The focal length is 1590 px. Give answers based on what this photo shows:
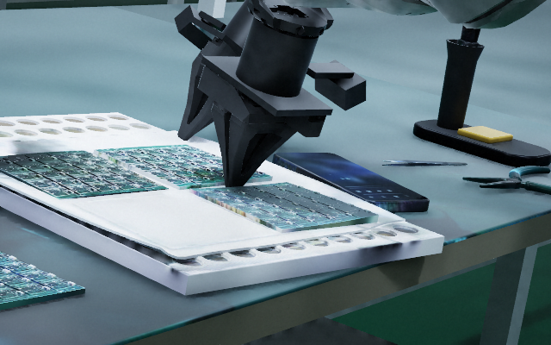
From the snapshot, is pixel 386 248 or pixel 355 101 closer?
pixel 386 248

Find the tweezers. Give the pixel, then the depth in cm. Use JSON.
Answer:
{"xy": [423, 162], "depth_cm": 166.1}

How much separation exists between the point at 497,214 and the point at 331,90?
229 mm

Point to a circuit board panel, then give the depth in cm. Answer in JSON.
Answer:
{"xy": [261, 206], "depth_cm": 131.8}

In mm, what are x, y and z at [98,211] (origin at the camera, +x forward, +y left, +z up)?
(1237, 138, -31)

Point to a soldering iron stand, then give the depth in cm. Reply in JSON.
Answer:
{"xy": [469, 138], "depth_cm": 177.3}

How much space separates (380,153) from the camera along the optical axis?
5.554 feet

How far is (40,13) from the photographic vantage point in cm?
222.3

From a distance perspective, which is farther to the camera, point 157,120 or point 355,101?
point 157,120

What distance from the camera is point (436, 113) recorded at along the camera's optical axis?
1968 mm

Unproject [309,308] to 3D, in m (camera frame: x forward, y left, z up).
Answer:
(1.213, -0.026, -0.104)

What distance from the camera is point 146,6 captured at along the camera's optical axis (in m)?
2.447

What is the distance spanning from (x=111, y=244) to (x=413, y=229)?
296mm

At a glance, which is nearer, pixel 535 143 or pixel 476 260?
pixel 476 260

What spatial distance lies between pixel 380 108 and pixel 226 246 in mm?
769

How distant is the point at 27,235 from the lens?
3.969 ft

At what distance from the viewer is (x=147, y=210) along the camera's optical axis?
4.142 feet

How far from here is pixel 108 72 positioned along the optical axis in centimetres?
188.2

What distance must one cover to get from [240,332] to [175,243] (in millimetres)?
93

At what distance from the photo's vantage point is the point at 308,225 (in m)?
1.284
